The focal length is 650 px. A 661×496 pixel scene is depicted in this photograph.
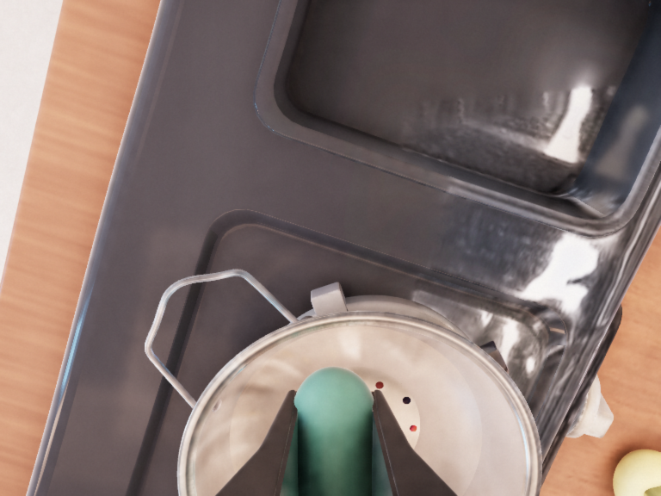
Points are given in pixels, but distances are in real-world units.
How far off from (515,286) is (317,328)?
0.067m

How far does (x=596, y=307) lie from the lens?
0.647 ft

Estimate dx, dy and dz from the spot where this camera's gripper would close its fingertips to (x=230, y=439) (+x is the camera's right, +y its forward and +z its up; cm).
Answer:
(-3.2, 1.7, -1.3)

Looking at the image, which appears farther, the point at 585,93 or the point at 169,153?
the point at 585,93

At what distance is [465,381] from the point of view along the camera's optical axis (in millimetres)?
189

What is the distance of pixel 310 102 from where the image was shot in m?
0.211

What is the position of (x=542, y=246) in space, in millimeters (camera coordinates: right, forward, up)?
(62, 192, 0)

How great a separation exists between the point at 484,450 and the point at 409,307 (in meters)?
0.048

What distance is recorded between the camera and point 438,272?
7.63 inches

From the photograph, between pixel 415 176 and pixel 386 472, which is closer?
pixel 386 472

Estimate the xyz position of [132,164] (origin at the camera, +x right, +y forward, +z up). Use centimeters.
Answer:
(-5.6, 18.4, 2.3)

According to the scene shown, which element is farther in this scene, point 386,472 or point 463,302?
point 463,302

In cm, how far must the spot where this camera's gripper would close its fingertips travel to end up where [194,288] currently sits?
5.7

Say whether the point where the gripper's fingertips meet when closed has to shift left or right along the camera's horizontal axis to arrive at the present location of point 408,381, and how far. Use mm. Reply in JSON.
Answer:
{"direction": "right", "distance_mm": 22}

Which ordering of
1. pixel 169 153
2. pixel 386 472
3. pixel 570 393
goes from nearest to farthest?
pixel 386 472 → pixel 169 153 → pixel 570 393

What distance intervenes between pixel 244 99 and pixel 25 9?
858mm

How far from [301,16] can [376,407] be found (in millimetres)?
115

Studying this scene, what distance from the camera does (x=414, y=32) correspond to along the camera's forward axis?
0.205 m

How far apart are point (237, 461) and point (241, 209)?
7.6cm

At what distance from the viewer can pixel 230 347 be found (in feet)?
0.667

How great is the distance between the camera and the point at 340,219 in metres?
0.189

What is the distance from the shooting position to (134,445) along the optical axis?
0.207 metres

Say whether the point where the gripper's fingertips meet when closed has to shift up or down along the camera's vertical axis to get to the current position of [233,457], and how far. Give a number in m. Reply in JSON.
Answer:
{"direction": "down", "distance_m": 0.019}

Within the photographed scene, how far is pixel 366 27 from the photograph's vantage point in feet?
0.672

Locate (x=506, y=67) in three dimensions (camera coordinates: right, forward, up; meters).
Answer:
(0.056, 0.208, 0.058)

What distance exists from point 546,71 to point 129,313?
0.495 ft

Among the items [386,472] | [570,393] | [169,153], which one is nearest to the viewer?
[386,472]
